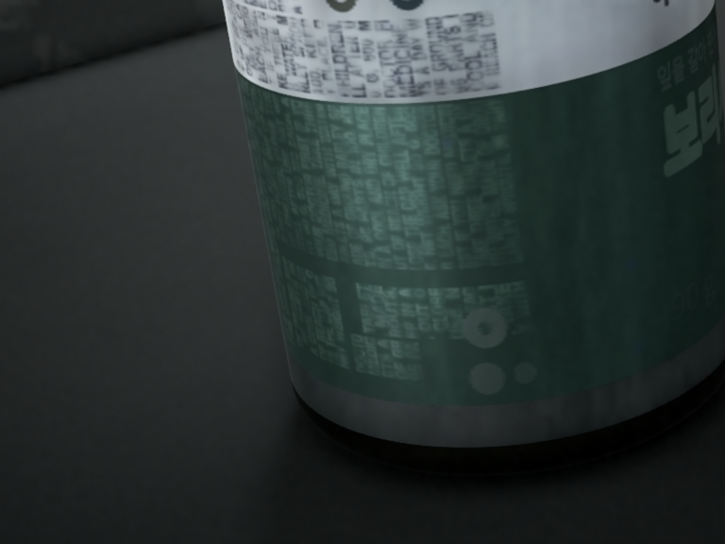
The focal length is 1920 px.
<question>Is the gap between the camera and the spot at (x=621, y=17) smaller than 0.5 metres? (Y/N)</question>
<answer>Y</answer>
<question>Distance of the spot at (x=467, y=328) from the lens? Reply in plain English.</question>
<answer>Approximately 0.237 metres.</answer>
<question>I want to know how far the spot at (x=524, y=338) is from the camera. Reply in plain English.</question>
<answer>Somewhere near 0.237 metres.</answer>
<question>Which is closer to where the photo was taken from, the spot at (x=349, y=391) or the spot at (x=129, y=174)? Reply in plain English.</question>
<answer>Looks like the spot at (x=349, y=391).</answer>
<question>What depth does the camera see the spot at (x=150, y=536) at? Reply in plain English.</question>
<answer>I'd say 0.250 metres.</answer>
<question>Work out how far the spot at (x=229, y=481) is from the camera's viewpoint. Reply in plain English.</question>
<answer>0.260 metres from the camera.</answer>
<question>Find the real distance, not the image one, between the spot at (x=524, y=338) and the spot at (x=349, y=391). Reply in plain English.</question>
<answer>Best guess: 0.026 metres.</answer>
